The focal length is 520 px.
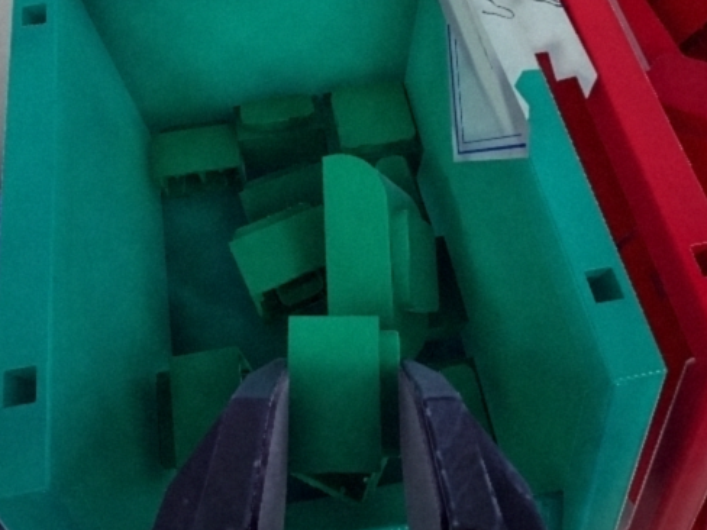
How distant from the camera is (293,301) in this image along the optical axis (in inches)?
6.61

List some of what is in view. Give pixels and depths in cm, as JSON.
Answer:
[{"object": "small green block", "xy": [361, 383], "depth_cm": 10.3}, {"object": "large green block", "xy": [394, 265], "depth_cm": 13.5}]

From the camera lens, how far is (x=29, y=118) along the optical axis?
0.110m

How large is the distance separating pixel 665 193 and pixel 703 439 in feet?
0.166

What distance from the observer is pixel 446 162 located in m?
0.163

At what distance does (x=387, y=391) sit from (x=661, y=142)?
0.257 ft

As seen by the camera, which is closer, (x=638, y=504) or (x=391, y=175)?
(x=638, y=504)

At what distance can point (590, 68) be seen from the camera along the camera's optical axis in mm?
120

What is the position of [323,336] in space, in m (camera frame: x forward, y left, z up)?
(0.105, 0.006, -0.015)

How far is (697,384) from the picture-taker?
0.336 feet

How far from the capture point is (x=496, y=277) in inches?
5.41

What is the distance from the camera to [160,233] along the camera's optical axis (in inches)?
7.19

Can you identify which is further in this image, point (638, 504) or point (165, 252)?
point (165, 252)

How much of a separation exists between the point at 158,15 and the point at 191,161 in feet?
0.157

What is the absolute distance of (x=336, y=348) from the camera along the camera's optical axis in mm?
105

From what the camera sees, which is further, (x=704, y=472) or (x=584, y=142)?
(x=584, y=142)

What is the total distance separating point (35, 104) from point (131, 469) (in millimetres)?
84

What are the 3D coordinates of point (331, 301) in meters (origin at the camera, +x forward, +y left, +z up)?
(0.139, 0.006, -0.010)
